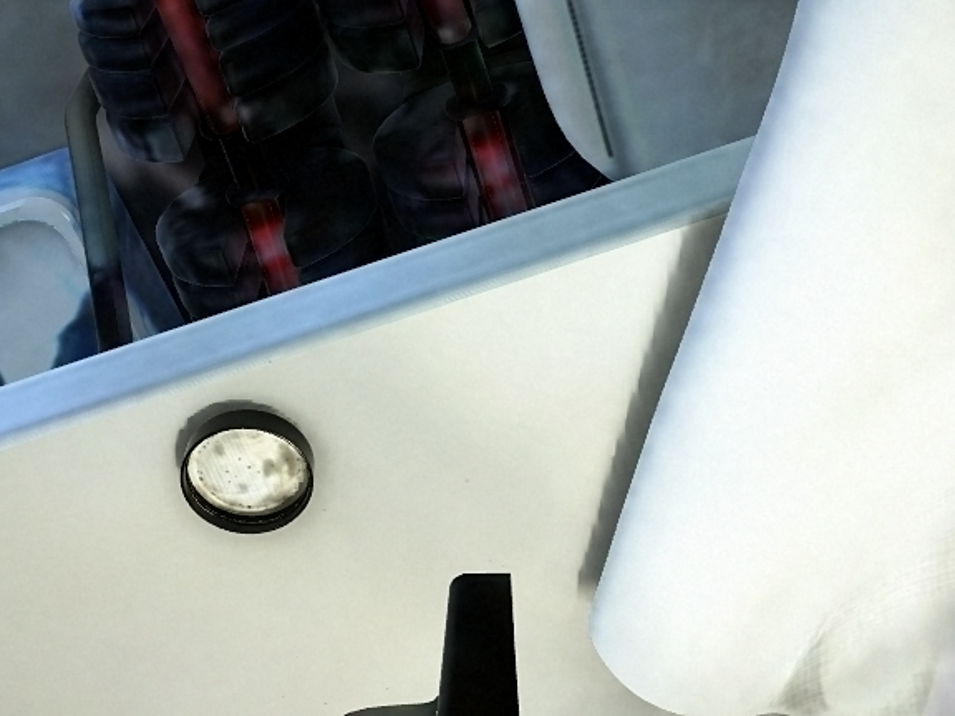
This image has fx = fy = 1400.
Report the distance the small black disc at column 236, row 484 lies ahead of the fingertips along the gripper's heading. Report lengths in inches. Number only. 14.2
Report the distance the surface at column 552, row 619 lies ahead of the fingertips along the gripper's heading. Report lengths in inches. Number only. 15.4
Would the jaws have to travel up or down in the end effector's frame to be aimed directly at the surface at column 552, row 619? down
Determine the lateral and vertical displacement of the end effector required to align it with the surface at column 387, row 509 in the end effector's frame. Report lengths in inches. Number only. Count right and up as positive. -2.8, -4.9
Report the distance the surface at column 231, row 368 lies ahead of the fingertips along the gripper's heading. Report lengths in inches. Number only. 13.9
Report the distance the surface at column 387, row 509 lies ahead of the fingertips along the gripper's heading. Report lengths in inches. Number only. 14.7
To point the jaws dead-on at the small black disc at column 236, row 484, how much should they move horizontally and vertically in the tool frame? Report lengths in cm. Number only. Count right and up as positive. -12.7, -11.0
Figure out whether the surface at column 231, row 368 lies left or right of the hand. left
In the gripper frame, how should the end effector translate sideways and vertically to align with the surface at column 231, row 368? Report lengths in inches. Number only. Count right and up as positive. -4.9, -2.4
